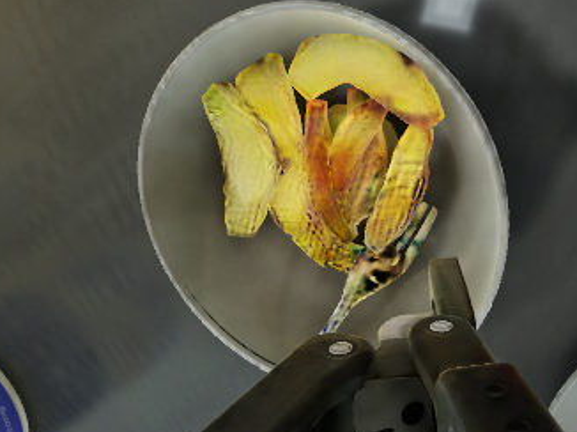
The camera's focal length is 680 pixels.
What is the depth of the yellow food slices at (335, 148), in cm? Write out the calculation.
Actual size: about 8.8 cm
Opposite edges: (203, 104), (428, 179)
Size in pixels = sqrt((428 - 203)^2 + (179 - 104)^2) = 237 px
Depth = focal length * actual size / size in pixels = 680 * 8.8 / 237 = 25.2 cm
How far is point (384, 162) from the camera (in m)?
0.262
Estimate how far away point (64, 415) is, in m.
0.437
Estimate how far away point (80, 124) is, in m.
0.341
